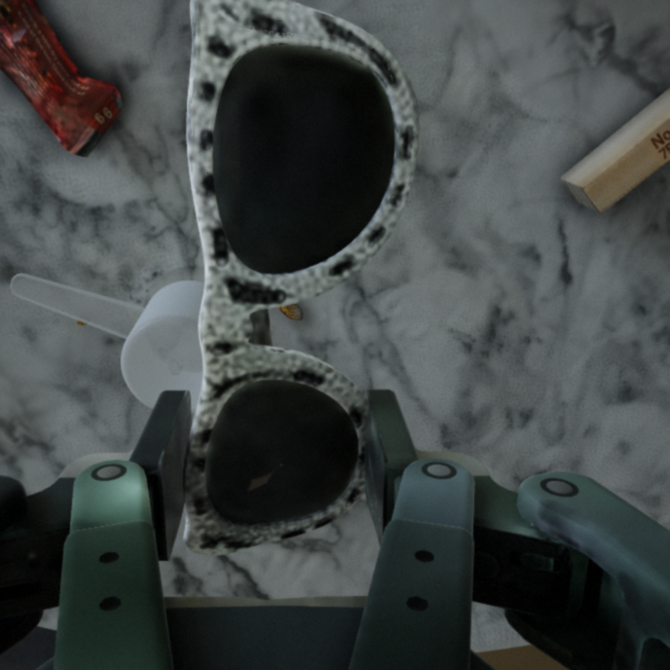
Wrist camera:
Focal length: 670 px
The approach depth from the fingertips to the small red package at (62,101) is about 14 centimeters.
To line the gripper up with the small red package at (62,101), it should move 9 centimeters left and 8 centimeters up.
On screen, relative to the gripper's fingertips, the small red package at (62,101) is higher.
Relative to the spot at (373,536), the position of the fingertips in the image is higher.
